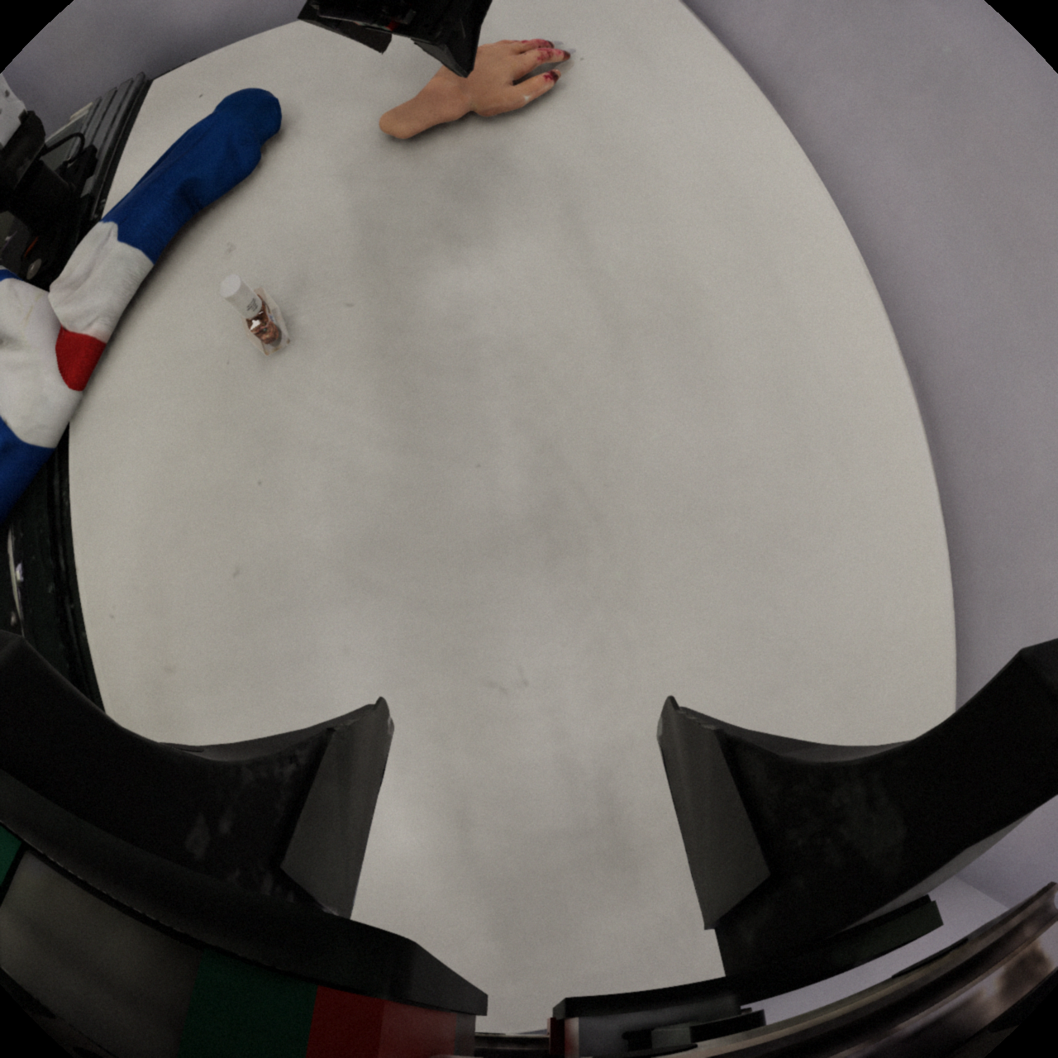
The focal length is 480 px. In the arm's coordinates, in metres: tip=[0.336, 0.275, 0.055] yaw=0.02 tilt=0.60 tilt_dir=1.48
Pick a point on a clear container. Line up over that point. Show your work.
Clear container: pixel (262, 329)
Where the gripper would land: (507, 625)
Offset right in the image ≈ -0.154 m
Offset up in the image ≈ 0.176 m
Image right, in the arm's axes = (cos(yaw), sin(yaw)) = (cos(0.02), sin(0.02)) = (1.000, 0.020)
Image up, in the arm's axes = (-sin(yaw), cos(yaw)) = (-0.020, 1.000)
Move = offset right · image right + offset up · image up = -0.154 · (1.000, 0.020) + 0.176 · (-0.020, 1.000) = (-0.158, 0.173) m
New position = tip + move = (0.336, 0.275) + (-0.158, 0.173) = (0.178, 0.448) m
Distance to move = √((-0.158)² + 0.173²) = 0.234 m
Lined up to begin with (within 0.02 m)? 0.234 ≥ 0.02, so no
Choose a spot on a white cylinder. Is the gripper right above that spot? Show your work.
White cylinder: pixel (236, 291)
Where the gripper would land: (507, 625)
Offset right in the image ≈ -0.156 m
Offset up in the image ≈ 0.184 m
Image right, in the arm's axes = (cos(yaw), sin(yaw)) = (cos(0.02), sin(0.02)) = (1.000, 0.020)
Image up, in the arm's axes = (-sin(yaw), cos(yaw)) = (-0.020, 1.000)
Move = offset right · image right + offset up · image up = -0.156 · (1.000, 0.020) + 0.184 · (-0.020, 1.000) = (-0.160, 0.181) m
New position = tip + move = (0.336, 0.275) + (-0.160, 0.181) = (0.176, 0.456) m
Distance to move = √((-0.160)² + 0.181²) = 0.242 m
Lined up (within 0.02 m)? 0.242 ≥ 0.02, so no
